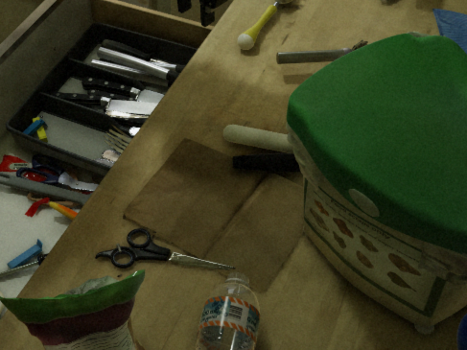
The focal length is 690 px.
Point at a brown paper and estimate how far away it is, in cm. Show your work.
Location: (241, 221)
Edges: (156, 171), (293, 247)
Apparent size = √((293 − 156)² + (247 − 171)²) = 157 px
Actual size ≈ 21.0 cm
Depth = focal length × actual size ÷ apparent size = 690 × 21.0 ÷ 157 = 92.3 cm
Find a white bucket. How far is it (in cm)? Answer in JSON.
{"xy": [410, 216], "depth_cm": 62.6}
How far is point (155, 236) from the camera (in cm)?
87.1
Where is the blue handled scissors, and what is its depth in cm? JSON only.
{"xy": [51, 165], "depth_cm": 119.5}
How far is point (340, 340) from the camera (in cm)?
76.7
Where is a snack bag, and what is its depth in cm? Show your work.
Location: (102, 309)
Edges: (8, 309), (132, 309)
Apparent size = 132 − 8 = 124 px
Actual size ≈ 11.0 cm
Depth = focal length × actual size ÷ apparent size = 690 × 11.0 ÷ 124 = 61.2 cm
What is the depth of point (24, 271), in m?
1.065
